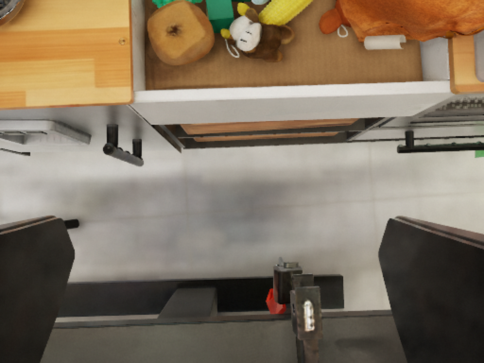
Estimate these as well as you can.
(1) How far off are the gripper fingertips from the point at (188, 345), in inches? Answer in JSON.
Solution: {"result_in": 11.0}
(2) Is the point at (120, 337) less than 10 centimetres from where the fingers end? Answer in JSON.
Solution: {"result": false}
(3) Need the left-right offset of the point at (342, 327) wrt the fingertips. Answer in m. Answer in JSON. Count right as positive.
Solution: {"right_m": 0.075}
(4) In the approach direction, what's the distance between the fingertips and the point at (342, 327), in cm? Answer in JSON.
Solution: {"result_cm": 11.9}
